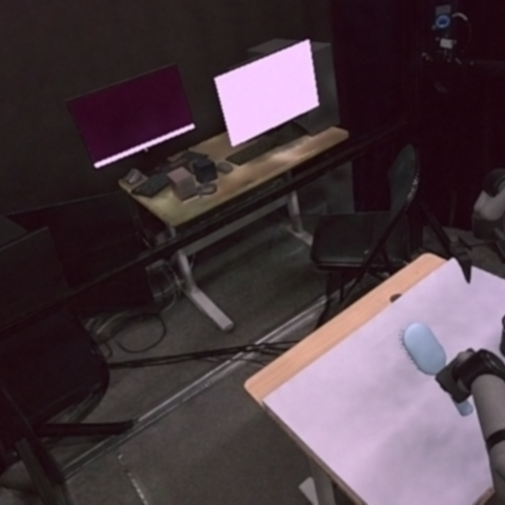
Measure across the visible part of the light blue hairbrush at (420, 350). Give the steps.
Actual size: about 7.3 cm
Endpoints: (410, 359), (436, 338)
Apparent size = sqrt((436 - 410)^2 + (359 - 338)^2) = 33 px
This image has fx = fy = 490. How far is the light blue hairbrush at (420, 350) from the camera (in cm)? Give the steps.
Distance = focal length * actual size / apparent size = 490 * 7.3 / 33 = 108.4 cm
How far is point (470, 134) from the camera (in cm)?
226.7
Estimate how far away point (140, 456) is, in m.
1.965
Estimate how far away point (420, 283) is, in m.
1.514
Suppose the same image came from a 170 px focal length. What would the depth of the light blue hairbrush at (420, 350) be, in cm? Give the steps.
Distance = focal length * actual size / apparent size = 170 * 7.3 / 33 = 37.6 cm
